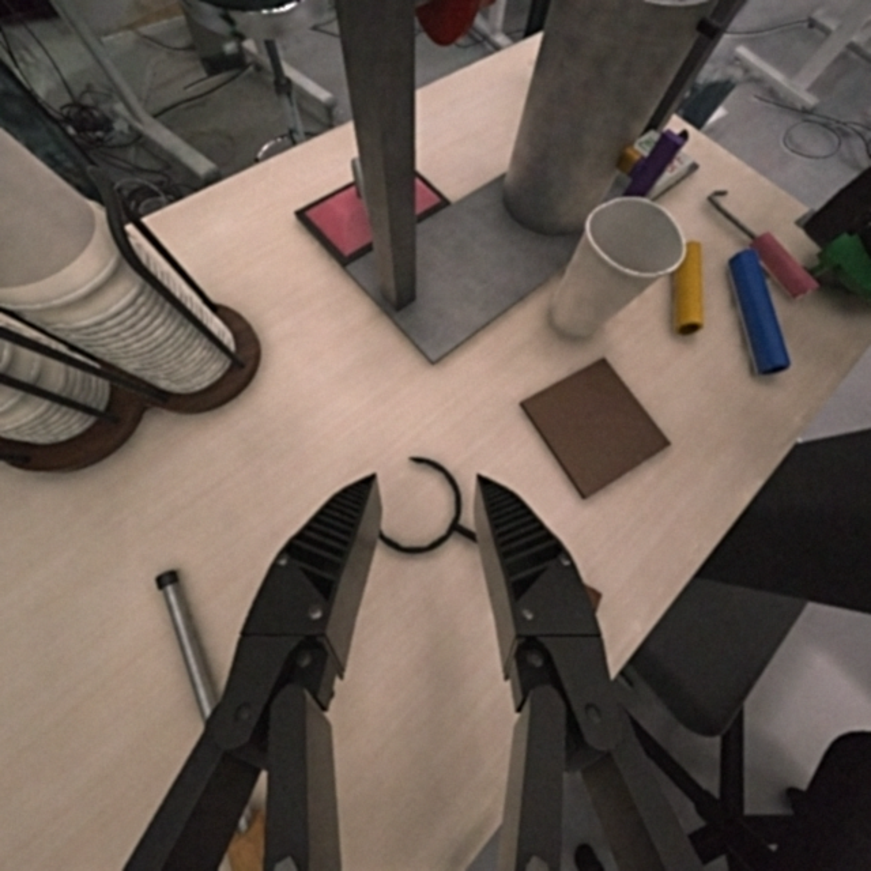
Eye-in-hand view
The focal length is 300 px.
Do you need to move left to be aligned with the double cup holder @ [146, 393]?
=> Yes.
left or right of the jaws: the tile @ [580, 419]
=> Right.
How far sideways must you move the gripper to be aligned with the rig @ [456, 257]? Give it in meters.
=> Right 0.026 meters.
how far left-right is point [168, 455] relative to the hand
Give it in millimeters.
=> Left 217 millimeters.
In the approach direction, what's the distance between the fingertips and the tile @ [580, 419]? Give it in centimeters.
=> ~13.3 centimeters.
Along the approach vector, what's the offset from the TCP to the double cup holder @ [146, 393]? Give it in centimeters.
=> ~10.8 centimeters.
